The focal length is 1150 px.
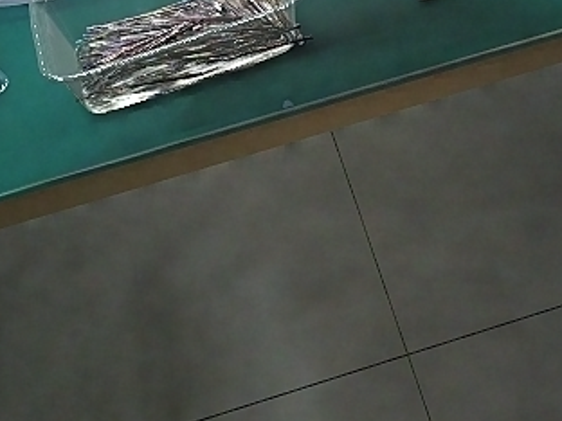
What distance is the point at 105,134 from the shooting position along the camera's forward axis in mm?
748

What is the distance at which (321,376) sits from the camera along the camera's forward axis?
1.526 meters

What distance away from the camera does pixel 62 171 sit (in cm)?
73.1

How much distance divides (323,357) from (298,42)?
0.846 m

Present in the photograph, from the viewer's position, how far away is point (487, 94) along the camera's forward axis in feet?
6.079

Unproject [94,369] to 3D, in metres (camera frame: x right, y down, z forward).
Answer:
(-0.254, 0.217, 1.632)

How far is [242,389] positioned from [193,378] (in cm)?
7.4

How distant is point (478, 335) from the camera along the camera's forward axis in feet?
4.956

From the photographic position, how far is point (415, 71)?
28.42 inches

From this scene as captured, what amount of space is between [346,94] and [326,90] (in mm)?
14

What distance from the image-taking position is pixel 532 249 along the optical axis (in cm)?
159.3

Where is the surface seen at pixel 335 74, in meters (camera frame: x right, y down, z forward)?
(0.035, -0.088, 0.738)

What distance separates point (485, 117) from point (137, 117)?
1.143 meters

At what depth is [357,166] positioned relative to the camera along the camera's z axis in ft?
5.911

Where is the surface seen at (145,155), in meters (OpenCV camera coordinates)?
(-0.084, -0.034, 0.727)

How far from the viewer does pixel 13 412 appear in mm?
1612
